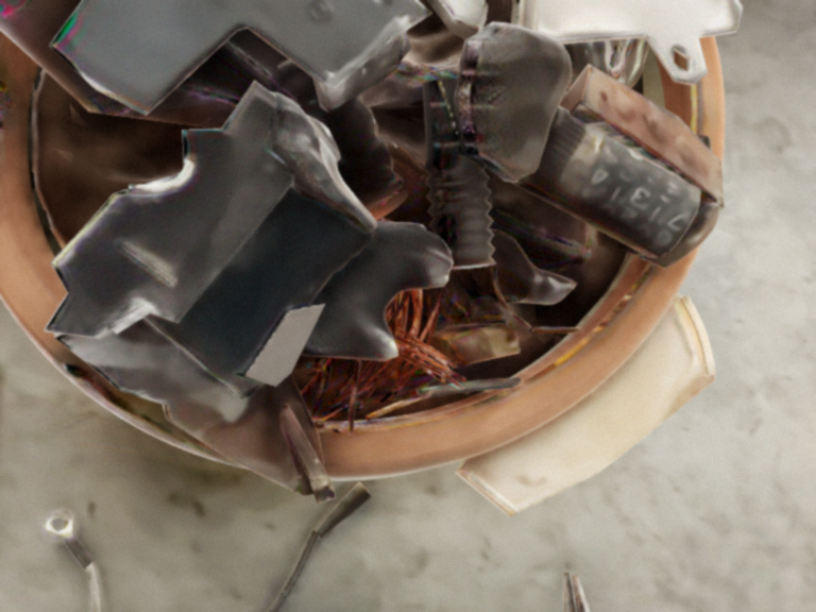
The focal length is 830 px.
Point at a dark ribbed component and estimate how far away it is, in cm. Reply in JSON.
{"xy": [471, 124], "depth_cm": 17.6}
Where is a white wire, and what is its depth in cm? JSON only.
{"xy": [48, 523], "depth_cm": 26.1}
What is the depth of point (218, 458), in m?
0.195
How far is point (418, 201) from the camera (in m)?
0.227
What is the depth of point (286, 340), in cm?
17.0
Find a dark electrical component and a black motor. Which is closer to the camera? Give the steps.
Dark electrical component: pixel (624, 141), depth ≈ 18.3 cm
Black motor: pixel (186, 278), depth ≈ 15.7 cm
Comparison: 15.7 < 18.3
Answer: black motor
